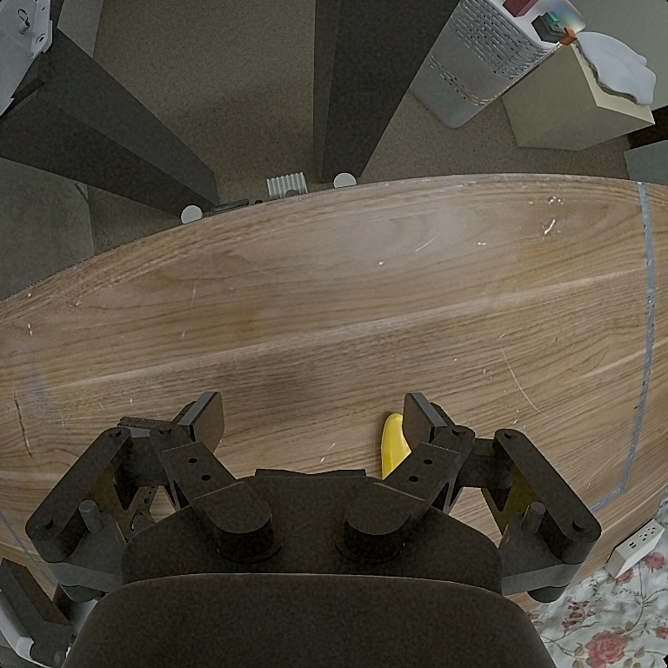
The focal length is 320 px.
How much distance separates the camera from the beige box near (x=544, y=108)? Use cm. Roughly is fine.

80 cm

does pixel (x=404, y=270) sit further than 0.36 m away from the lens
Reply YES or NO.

NO

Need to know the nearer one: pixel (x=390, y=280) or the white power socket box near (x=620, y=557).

Pixel (x=390, y=280)

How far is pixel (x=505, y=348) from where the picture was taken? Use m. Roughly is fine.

0.27 m

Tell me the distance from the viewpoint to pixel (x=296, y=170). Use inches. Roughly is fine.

40 in

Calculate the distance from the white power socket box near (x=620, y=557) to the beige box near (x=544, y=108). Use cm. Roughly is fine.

135 cm

